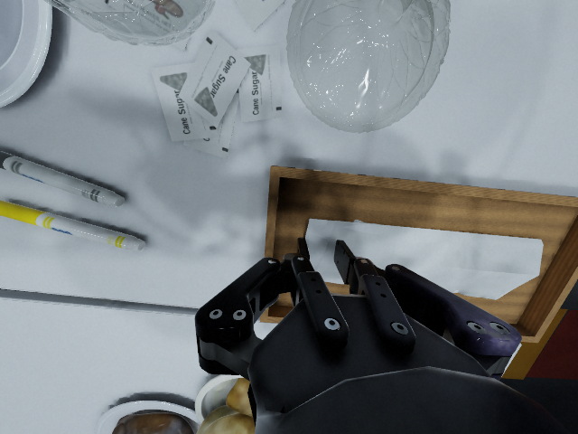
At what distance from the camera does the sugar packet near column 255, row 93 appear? 0.157 m
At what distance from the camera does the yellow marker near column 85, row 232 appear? 0.179 m
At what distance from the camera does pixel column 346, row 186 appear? 0.174 m
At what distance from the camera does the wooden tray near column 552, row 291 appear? 0.195 m
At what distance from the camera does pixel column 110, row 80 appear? 0.156 m
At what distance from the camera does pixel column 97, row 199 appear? 0.170 m
